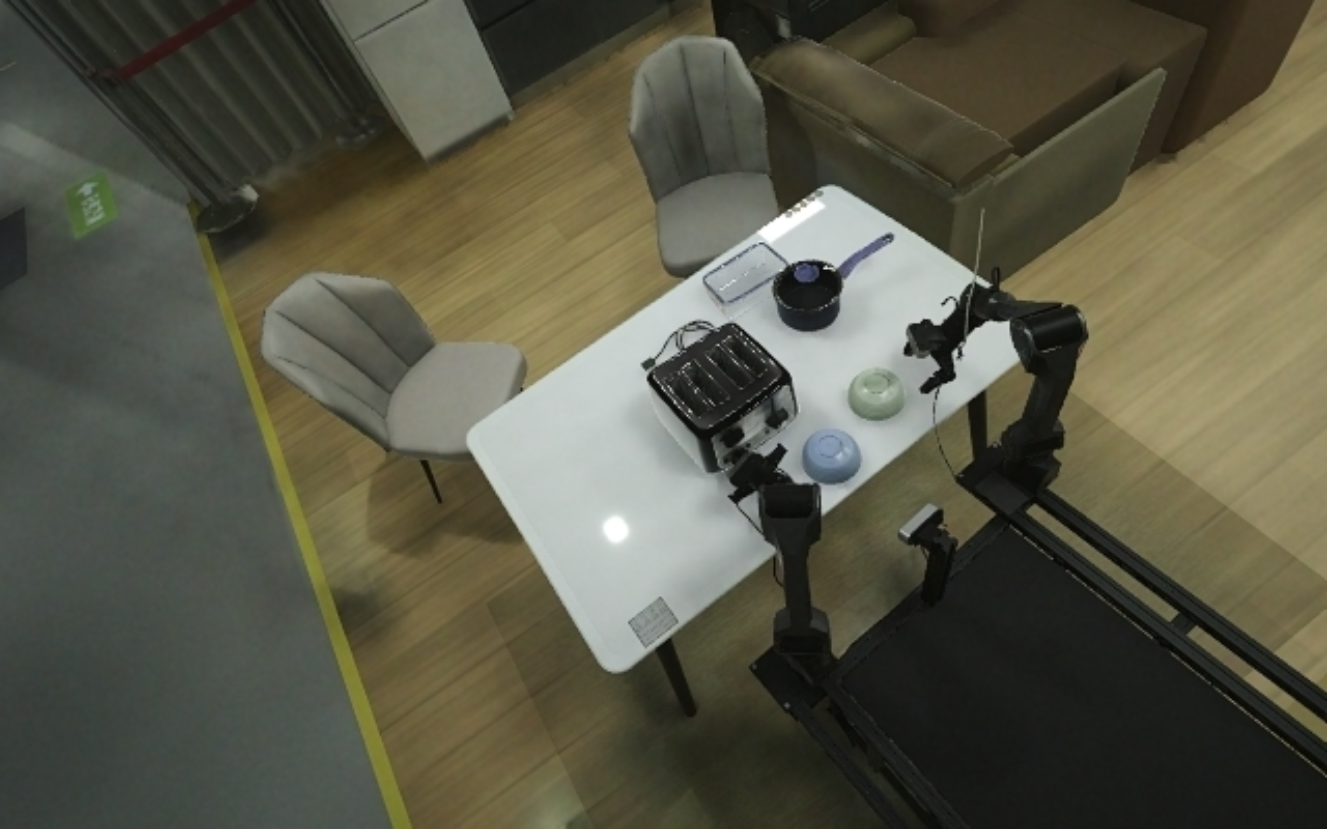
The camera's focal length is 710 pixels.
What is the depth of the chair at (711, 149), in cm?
243.7
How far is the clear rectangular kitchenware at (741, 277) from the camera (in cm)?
183.6
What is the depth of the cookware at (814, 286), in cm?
169.4
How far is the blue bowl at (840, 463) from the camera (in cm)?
148.9
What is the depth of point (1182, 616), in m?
1.297
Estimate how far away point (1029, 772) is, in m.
1.223
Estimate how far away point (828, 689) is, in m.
1.347
